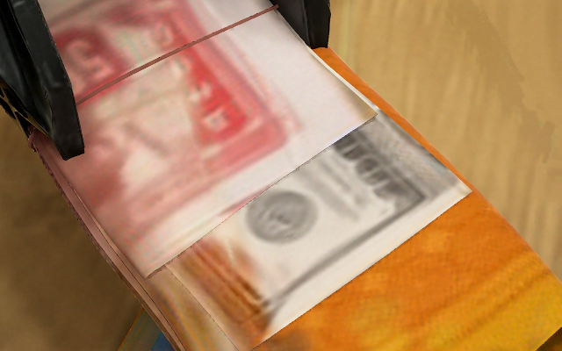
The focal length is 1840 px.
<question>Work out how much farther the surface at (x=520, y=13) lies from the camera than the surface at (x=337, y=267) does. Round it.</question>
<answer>19cm</answer>
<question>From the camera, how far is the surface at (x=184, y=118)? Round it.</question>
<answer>47cm</answer>
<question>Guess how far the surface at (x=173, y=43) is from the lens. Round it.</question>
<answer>48cm</answer>
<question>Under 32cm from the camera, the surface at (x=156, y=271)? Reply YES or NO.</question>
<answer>NO</answer>
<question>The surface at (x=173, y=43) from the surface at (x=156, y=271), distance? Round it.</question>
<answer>7cm</answer>
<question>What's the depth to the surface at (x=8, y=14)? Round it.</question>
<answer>45cm</answer>
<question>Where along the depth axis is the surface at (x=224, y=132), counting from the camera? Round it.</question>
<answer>47cm</answer>
